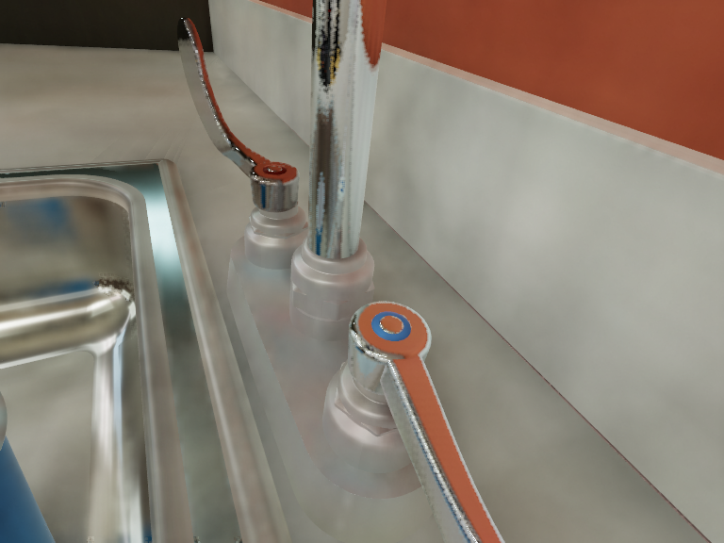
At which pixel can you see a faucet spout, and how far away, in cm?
(340, 169), 11.3 cm

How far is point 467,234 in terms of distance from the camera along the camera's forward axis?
0.204 metres

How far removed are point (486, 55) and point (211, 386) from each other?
197mm

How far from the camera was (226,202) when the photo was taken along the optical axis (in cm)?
27.6

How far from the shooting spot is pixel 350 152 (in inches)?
4.36

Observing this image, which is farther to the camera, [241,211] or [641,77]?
[241,211]

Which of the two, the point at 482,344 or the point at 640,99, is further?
the point at 482,344

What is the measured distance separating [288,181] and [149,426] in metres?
0.105

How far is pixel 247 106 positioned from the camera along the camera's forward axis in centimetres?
47.0

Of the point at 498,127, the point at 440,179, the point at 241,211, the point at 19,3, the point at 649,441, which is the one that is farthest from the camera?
the point at 19,3

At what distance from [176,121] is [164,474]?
0.378m

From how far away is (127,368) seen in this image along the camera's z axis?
28.1 centimetres

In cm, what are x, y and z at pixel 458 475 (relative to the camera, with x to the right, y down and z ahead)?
(1.7, 3.7, 7.0)

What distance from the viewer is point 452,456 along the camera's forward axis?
2.88 inches

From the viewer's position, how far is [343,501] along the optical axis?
0.109 metres

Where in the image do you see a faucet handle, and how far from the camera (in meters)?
(381,339), 0.093 meters

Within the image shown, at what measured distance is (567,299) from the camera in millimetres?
158

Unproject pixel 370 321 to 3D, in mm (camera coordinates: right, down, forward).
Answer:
(2, 13, 98)

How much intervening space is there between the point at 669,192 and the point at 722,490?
0.310 ft
